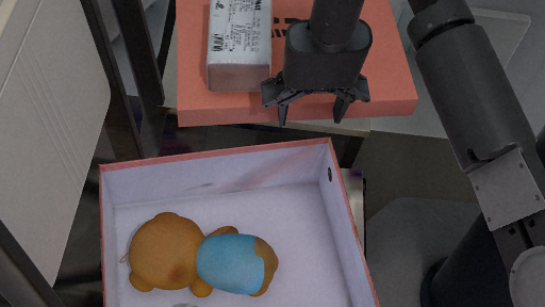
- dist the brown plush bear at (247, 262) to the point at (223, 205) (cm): 15.5
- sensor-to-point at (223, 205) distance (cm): 95.0
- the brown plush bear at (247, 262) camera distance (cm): 81.4
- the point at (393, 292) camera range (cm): 129.3
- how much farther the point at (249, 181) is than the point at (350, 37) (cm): 30.3
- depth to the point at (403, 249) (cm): 135.3
